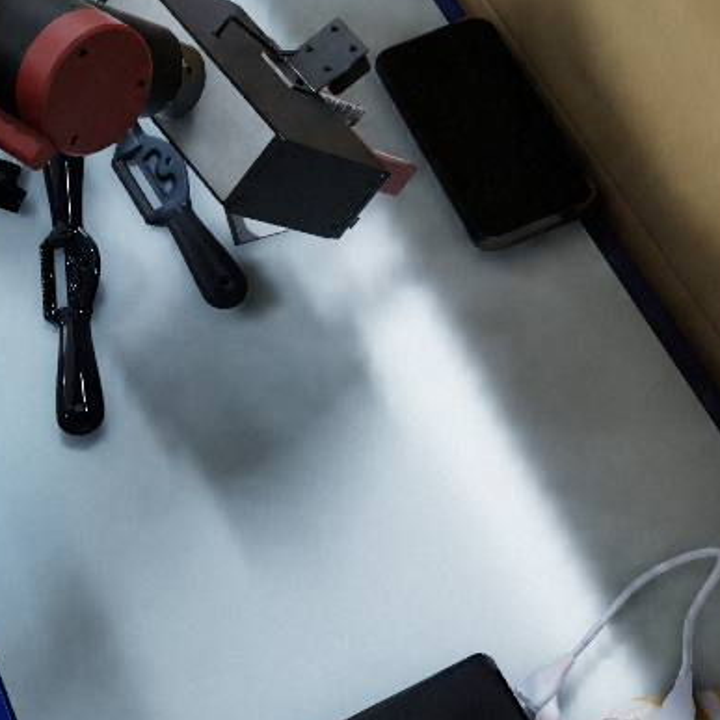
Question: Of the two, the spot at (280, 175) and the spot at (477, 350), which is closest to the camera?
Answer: The spot at (280, 175)

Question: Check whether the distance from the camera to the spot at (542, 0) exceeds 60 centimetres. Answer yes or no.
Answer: Yes

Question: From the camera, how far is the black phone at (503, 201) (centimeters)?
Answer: 98.3 centimetres

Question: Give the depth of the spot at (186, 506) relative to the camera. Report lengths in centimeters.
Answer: 91.5 centimetres

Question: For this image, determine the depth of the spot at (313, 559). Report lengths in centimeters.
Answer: 89.5 centimetres

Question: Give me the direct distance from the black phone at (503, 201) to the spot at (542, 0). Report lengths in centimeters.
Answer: 11.0 centimetres

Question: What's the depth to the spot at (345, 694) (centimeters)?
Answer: 85.6 centimetres

